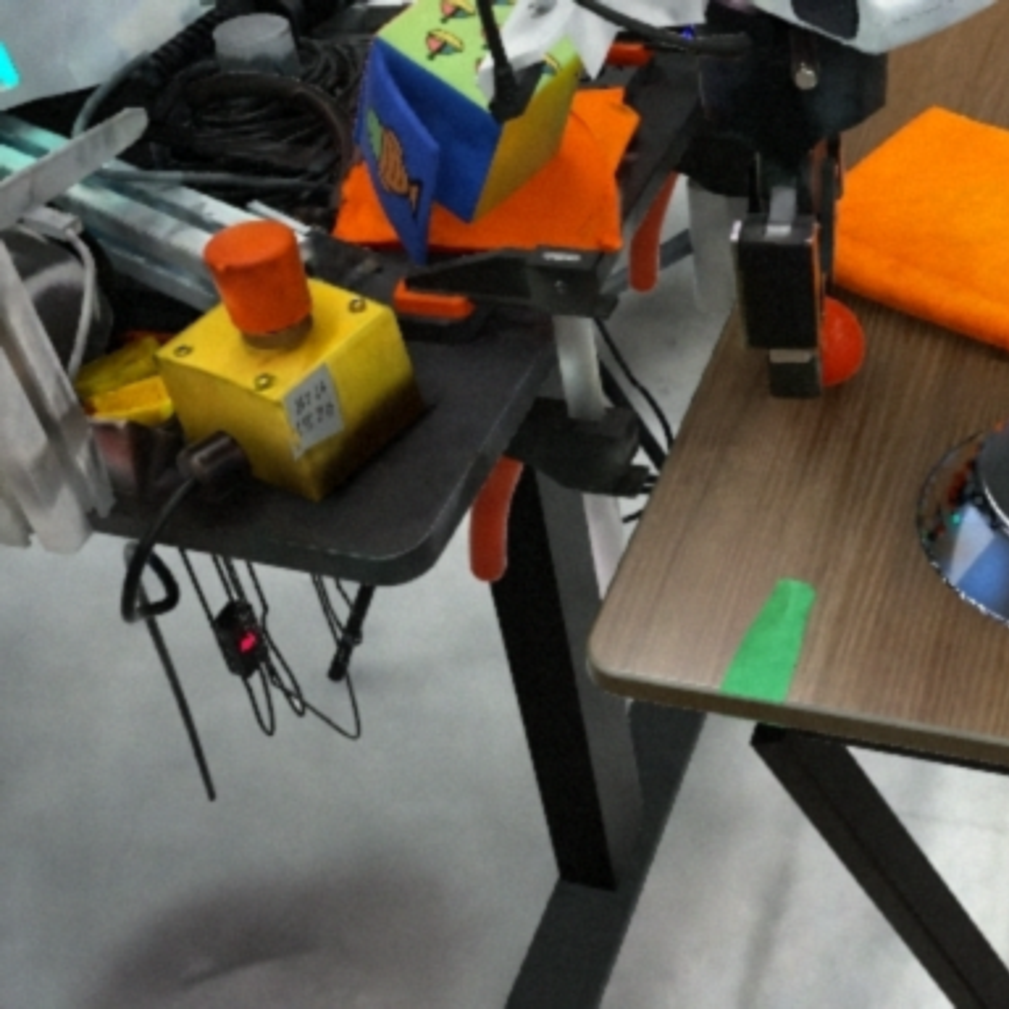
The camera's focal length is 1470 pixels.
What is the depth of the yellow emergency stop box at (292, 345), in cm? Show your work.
Real size ≈ 9.8 cm
Edges: (187, 438), (354, 292)
Size in the image = √((354 − 187)² + (438 − 292)²) = 222 px
Distance from the camera = focal length × real size / size in the image = 1470 × 9.8 / 222 = 64.9 cm
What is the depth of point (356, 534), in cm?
60.7
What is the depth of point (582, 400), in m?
0.719
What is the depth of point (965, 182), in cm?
74.1
